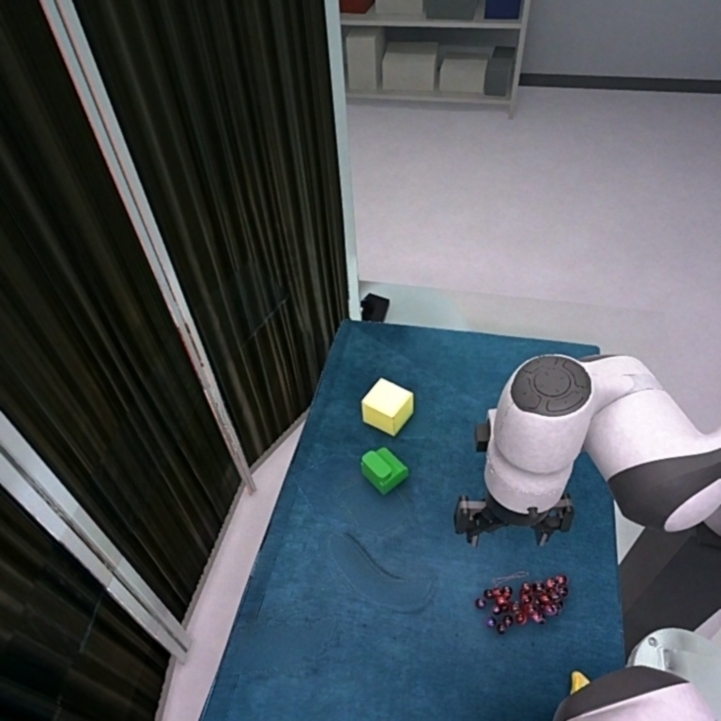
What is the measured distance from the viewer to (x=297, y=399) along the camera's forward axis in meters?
1.92

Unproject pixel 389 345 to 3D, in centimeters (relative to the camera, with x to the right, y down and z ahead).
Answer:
(6.6, -3.3, 133.3)

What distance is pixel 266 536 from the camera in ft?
3.41

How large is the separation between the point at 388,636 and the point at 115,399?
2.173 ft

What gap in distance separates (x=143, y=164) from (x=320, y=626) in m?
0.88

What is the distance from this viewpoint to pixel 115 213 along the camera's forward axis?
1.06m

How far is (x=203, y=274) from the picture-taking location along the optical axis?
52.04 inches

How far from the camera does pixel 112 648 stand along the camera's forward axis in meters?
1.19

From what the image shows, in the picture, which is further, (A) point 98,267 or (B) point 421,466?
(B) point 421,466

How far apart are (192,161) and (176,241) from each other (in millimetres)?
169

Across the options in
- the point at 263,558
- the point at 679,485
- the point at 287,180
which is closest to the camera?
the point at 679,485

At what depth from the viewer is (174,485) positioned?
1.41 metres

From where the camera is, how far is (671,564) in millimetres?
1088

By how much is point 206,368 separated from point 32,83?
2.495 feet

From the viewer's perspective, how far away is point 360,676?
88.0cm

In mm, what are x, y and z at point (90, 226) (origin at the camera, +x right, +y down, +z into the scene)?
(-463, -229, 995)

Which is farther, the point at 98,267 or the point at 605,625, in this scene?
the point at 98,267
